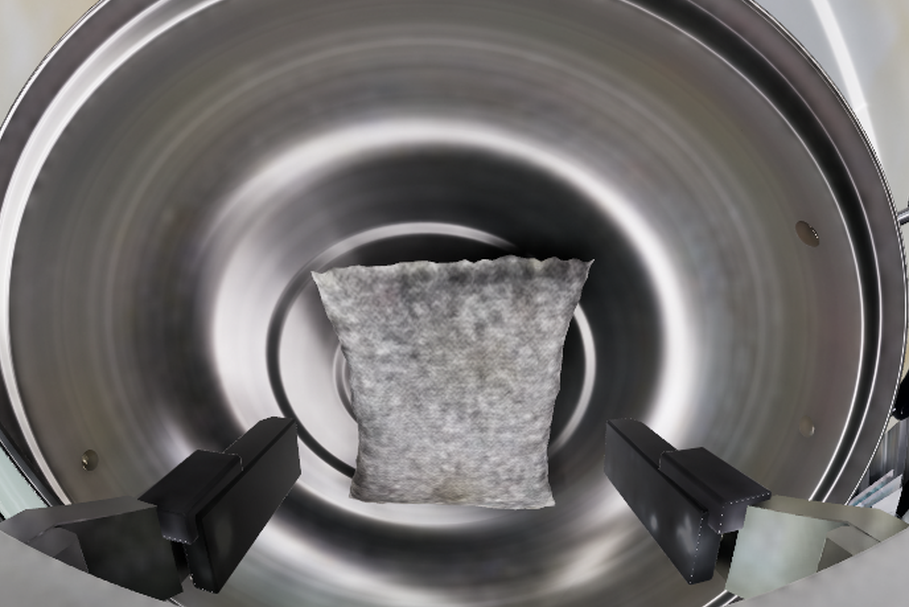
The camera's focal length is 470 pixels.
**Question:** up or down, tool frame, gripper line to the spot at (704,307), how far
Measure in m.
**Answer:** Approximately 0.035 metres up.

**Question:** Is the arm lined up on the spot at (159,229), give or take 0.051 metres? (Y/N)
**Answer:** N

**Question:** What would it take, sideways and vertically, for the arm to point at the spot at (138,474) (m)?
**Answer:** 0.128 metres left and 0.036 metres down should do it.

**Question:** To get my fingers lined up with the spot at (704,307), which way and how far do I move sideways (m)?
**Answer:** Looks like 0.091 metres right.

**Question:** Can you tell how far the spot at (159,229) is from the camera (m)?
**Answer:** Maybe 0.139 metres.

